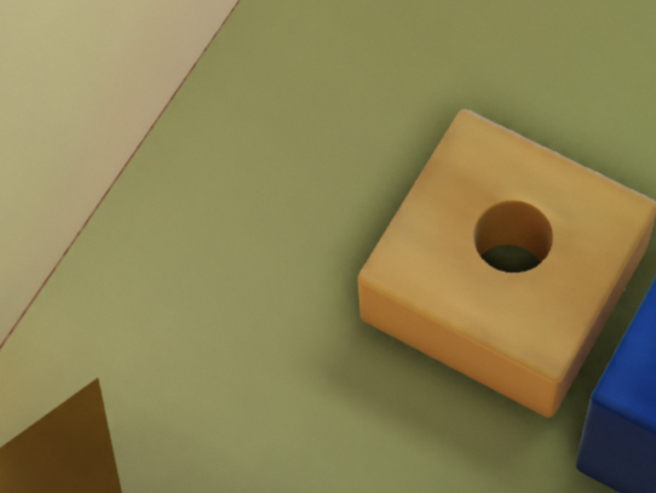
is the surface at [499, 139] further away than 14 cm from cam
=> yes
Judging from the image, how far is the wooden square block near [524, 338] from the surface at [311, 359]? I need it in centimetres.
=> around 3.2 cm
So how far away from us is the wooden square block near [524, 338] in this picture? I need it in centimetres.
=> around 24.8 cm
Say the depth of the surface at [288, 40]. I need it in centimetres.
=> around 28.4 cm
